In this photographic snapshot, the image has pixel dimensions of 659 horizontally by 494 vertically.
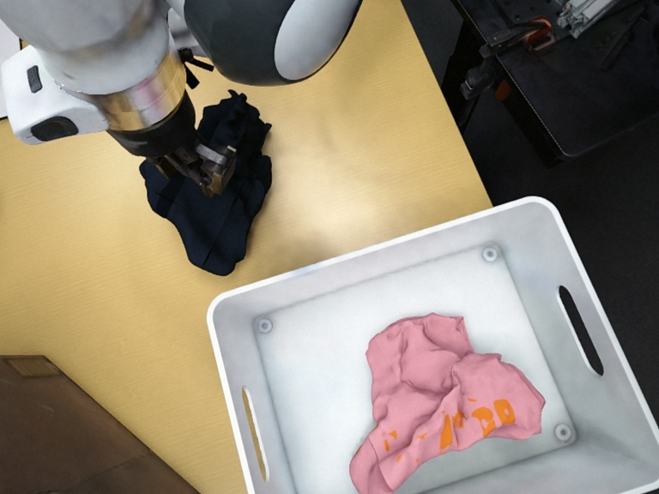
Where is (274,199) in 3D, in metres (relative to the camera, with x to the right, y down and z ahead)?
(-0.081, -0.069, 0.672)

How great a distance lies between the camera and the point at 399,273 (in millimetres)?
632

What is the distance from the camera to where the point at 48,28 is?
9.86 inches

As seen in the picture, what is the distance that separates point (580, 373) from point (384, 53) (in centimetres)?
52.5

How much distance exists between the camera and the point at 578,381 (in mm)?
528

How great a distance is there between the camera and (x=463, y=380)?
51.9 cm

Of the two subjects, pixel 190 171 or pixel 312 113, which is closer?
pixel 190 171

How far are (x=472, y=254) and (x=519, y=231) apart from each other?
8.6 cm

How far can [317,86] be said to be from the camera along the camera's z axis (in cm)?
71.2

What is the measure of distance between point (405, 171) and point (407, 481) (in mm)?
414

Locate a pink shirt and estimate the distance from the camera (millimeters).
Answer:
[434, 405], 514 millimeters

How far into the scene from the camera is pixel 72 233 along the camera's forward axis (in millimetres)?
679

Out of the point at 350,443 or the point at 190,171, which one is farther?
the point at 350,443

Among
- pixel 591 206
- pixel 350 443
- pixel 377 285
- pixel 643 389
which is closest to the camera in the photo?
pixel 350 443

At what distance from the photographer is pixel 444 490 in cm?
54.8

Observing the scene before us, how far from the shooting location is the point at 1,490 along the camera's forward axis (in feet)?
1.224

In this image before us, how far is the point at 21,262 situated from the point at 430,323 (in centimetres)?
59.1

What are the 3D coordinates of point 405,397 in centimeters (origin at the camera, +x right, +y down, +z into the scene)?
(8.8, 17.4, 53.4)
